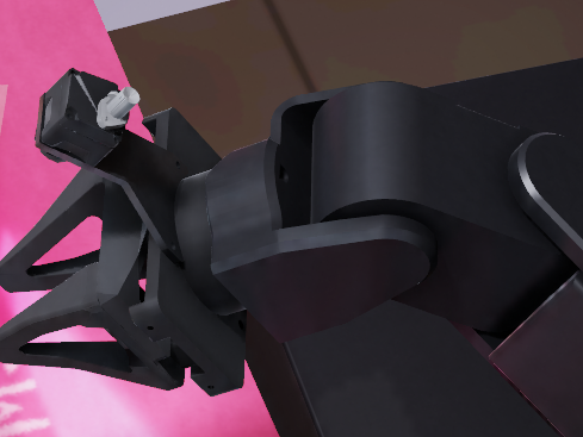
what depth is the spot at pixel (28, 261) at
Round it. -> ~114 centimetres
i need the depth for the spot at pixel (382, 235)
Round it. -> ~103 centimetres
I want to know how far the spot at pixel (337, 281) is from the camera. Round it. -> ~106 centimetres
